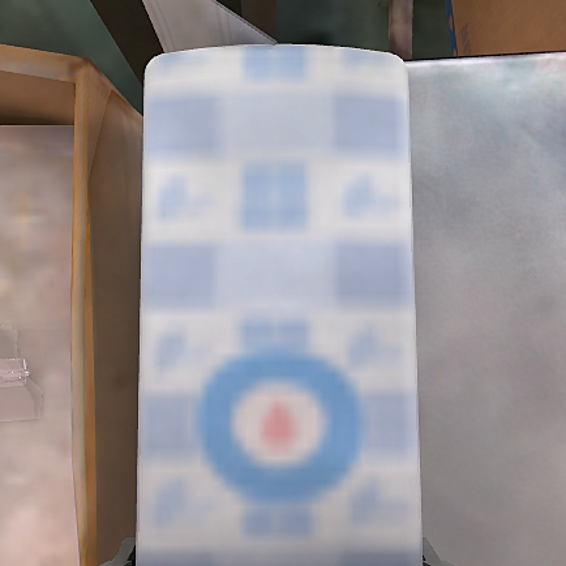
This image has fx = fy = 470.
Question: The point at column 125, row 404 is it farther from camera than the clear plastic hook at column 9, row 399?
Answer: Nope.

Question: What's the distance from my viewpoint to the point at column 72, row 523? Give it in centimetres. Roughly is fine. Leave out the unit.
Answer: 29

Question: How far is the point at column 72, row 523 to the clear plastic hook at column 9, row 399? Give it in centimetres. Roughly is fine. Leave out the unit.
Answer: 8

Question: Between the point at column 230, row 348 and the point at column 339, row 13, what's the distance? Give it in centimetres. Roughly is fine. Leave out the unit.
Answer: 118

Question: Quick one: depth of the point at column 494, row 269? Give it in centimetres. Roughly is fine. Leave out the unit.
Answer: 31

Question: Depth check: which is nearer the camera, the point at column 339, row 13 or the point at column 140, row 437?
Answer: point at column 140, row 437

